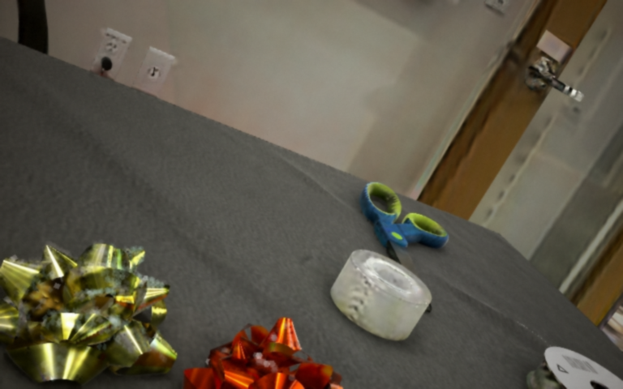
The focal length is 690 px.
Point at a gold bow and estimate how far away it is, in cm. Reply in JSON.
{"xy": [88, 304], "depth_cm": 24.1}
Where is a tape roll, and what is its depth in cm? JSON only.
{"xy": [367, 301], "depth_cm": 38.5}
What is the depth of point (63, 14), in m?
1.657
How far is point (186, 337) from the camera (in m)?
0.298
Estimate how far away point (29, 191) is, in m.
0.343
